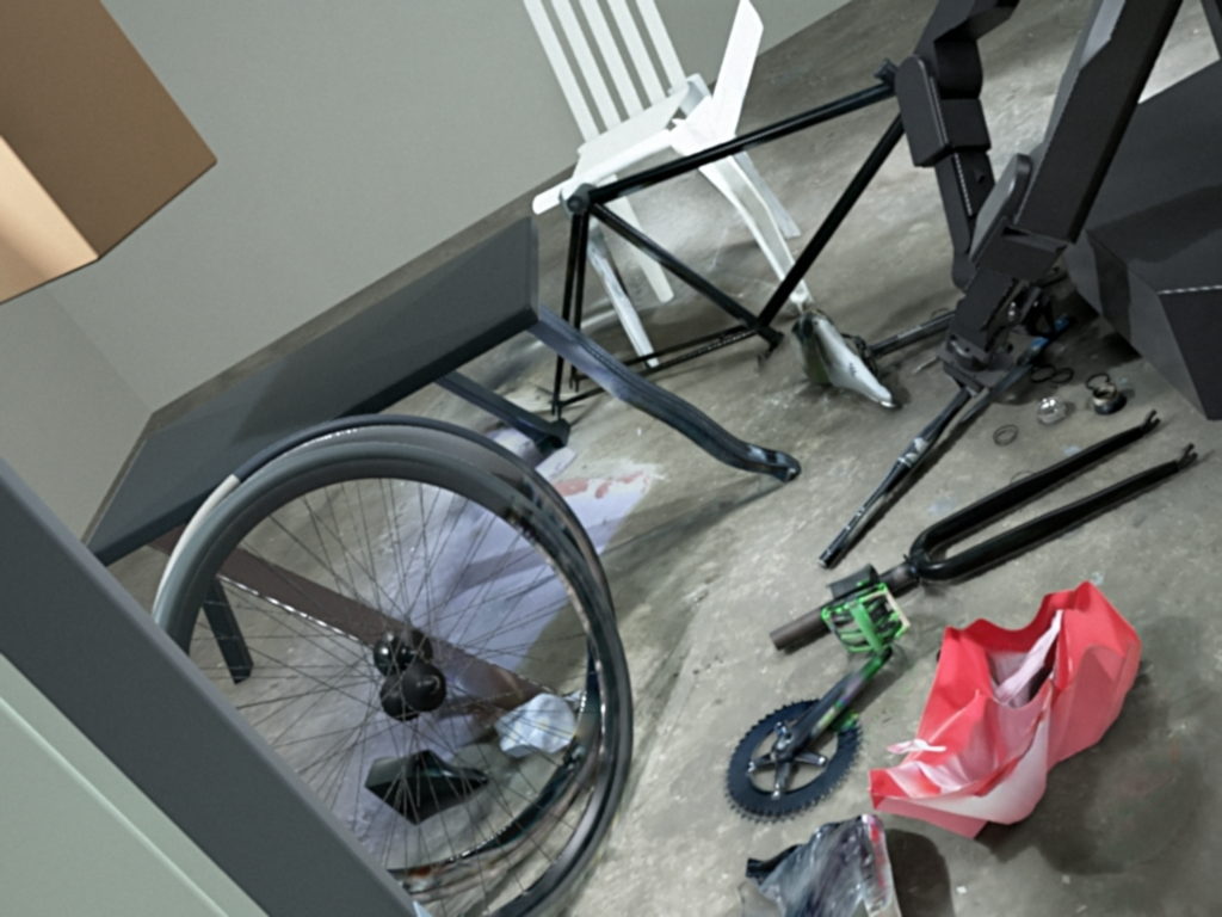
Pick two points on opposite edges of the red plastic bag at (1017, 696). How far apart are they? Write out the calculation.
Physical size: about 31.5 cm
Edges: (946, 828), (1080, 584)
Apparent size = sqrt((1080 - 946)^2 + (828 - 584)^2) = 278 px
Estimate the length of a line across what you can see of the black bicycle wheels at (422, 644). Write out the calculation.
Physical size: about 66.2 cm
Edges: (260, 473), (608, 841)
Apparent size = sqrt((608 - 260)^2 + (841 - 473)^2) = 506 px
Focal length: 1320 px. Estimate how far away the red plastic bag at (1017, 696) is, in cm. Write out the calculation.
Distance = focal length * physical size / apparent size = 1320 * 31.5 / 278 = 149.6 cm
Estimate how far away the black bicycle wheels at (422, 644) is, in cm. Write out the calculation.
Distance = focal length * physical size / apparent size = 1320 * 66.2 / 506 = 172.7 cm
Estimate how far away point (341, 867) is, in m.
1.108
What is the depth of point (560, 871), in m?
1.701
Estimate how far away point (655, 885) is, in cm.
165.7
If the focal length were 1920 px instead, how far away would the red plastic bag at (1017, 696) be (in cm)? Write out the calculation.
Distance = focal length * physical size / apparent size = 1920 * 31.5 / 278 = 217.6 cm
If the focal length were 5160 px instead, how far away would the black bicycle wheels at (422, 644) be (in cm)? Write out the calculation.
Distance = focal length * physical size / apparent size = 5160 * 66.2 / 506 = 675.1 cm
